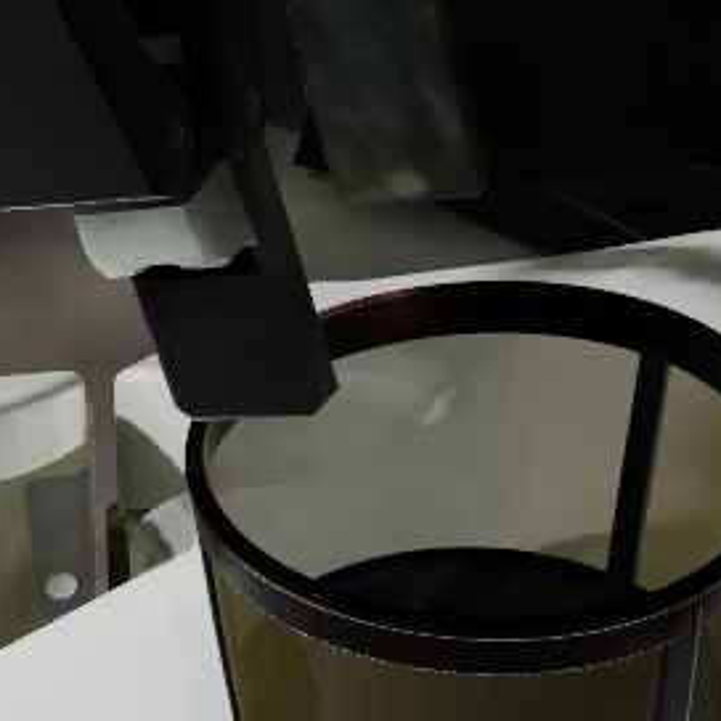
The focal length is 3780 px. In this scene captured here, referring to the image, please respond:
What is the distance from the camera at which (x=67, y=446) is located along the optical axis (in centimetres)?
73.6

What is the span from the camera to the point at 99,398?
2306 mm

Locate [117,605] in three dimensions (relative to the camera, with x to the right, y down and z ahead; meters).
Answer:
(-0.039, 0.039, 0.599)

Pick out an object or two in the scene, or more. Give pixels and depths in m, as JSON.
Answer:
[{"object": "dark round strainer", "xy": [489, 467], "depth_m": 0.602}]

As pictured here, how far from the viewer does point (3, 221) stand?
2.483m

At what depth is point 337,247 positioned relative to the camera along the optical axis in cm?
246.1

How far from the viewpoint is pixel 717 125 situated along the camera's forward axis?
2.436 metres

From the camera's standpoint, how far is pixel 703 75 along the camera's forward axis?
7.968 ft

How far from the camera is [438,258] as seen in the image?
245.1 cm

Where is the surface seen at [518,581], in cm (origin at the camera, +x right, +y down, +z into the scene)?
(2.5, 3.5, 60.3)

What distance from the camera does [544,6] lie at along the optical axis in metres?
2.443
